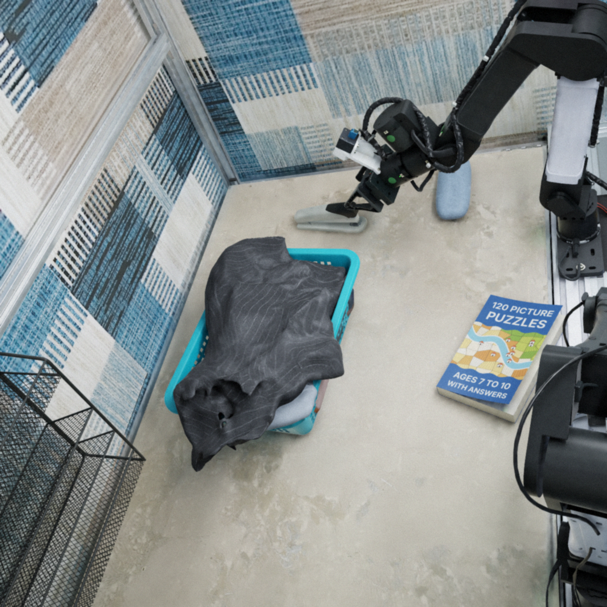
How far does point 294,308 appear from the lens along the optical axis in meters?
1.10

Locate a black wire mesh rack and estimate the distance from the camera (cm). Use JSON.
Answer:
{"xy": [10, 384], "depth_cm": 91.1}

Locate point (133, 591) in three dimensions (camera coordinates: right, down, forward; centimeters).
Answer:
(-25.9, 43.7, 103.1)

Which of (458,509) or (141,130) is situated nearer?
(458,509)

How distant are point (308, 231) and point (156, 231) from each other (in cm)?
31.3

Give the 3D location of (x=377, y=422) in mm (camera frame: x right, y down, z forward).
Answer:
(117, 189, 1078)

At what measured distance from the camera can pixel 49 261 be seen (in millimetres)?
1103

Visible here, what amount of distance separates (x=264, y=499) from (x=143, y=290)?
0.50m

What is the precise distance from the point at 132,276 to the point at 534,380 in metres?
0.76

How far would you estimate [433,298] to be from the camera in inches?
47.15

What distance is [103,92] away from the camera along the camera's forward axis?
124.4 centimetres

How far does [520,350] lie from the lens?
102.5cm

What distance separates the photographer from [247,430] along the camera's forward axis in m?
0.95

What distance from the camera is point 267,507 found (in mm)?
1046

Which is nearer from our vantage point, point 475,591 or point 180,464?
point 475,591

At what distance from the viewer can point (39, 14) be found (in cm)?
108.6

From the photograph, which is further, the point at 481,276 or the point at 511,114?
the point at 511,114

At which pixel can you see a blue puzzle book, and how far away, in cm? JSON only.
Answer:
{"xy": [503, 367], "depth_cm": 102.0}

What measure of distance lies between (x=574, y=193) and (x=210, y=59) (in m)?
0.78
